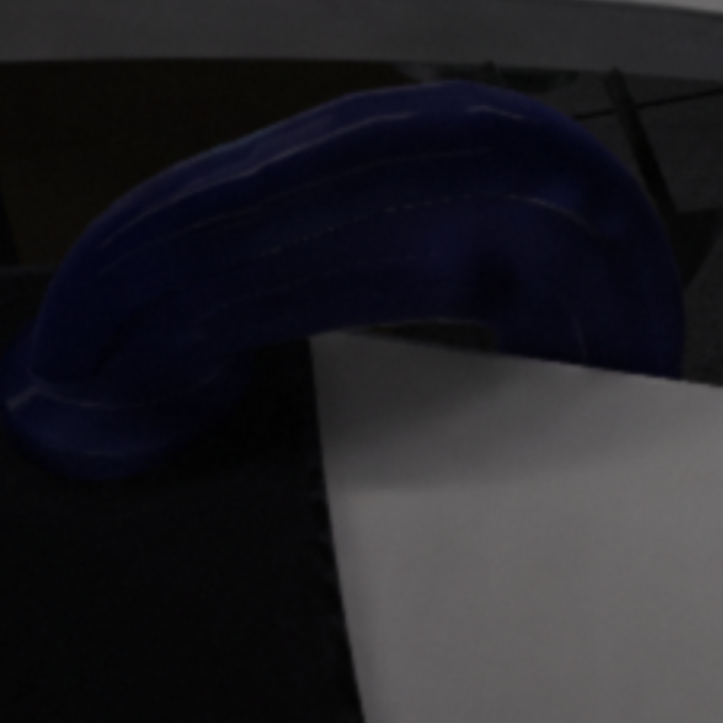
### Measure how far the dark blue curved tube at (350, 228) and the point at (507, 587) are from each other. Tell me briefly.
They're about 3.9 cm apart.

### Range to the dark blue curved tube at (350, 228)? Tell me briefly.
It's roughly 7.5 cm from the lens.

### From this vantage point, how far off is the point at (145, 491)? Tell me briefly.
The camera is 7.1 cm from the point at (145, 491).

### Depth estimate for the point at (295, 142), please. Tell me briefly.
The point at (295, 142) sits about 6.9 cm away.

